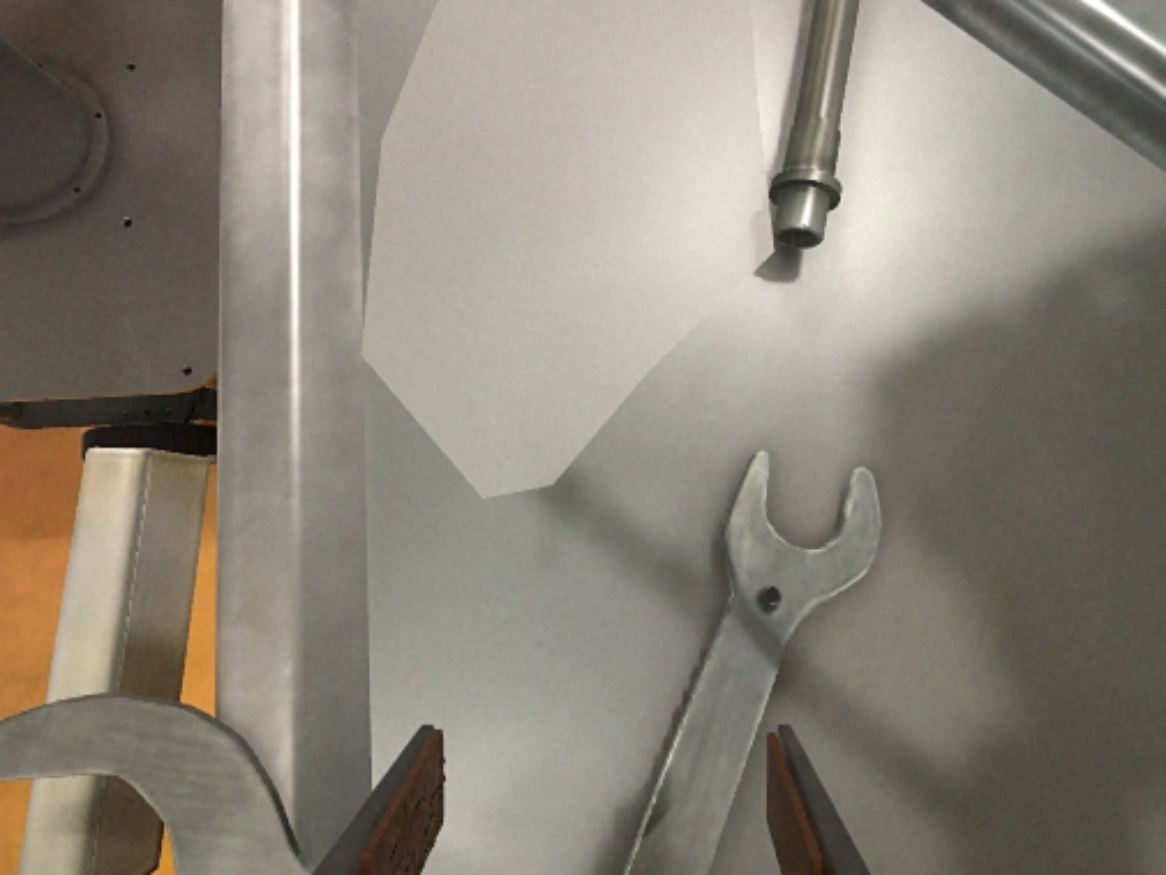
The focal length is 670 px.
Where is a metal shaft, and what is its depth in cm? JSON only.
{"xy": [813, 137], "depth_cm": 27.6}
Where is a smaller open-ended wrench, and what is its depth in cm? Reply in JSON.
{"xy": [677, 820], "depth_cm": 24.9}
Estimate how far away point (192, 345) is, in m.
0.738
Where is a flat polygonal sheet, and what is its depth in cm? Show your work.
Position in the image: (557, 151)
Opposite edges: (378, 182), (765, 182)
Size in pixels = 765 − 378 = 387 px
Actual size ≈ 16.7 cm
Depth = focal length × actual size / size in pixels = 670 × 16.7 / 387 = 28.9 cm
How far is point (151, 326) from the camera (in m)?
0.737
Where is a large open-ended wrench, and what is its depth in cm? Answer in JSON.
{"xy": [220, 850], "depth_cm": 23.1}
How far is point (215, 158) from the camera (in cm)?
76.4
